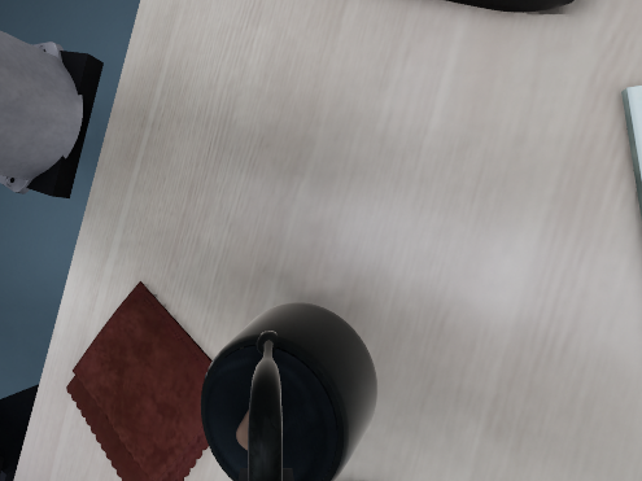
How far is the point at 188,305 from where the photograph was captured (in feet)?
1.168

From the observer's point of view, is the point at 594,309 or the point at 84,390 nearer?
the point at 594,309

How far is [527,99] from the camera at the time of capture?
0.296 metres

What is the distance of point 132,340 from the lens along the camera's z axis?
0.363 meters

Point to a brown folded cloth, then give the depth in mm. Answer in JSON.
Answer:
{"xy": [123, 469], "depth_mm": 370}

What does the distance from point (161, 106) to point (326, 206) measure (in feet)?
0.711

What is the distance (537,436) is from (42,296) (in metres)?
1.843

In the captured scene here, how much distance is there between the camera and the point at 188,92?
355 mm

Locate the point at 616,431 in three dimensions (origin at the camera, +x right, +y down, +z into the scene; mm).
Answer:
(194, 125, 290)

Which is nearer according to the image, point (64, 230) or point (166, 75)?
point (166, 75)

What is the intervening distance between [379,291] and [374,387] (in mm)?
111

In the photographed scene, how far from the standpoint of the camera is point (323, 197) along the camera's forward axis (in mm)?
328

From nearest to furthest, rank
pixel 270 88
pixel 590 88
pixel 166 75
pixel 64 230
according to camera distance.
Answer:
pixel 590 88, pixel 270 88, pixel 166 75, pixel 64 230

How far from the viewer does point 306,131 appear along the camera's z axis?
13.00 inches

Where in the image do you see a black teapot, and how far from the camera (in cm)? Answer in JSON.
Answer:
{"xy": [331, 335], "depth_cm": 20.5}

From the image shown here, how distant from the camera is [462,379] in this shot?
308 mm

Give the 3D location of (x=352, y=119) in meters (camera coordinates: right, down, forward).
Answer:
(0.024, -0.111, 0.322)

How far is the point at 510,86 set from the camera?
0.977 ft
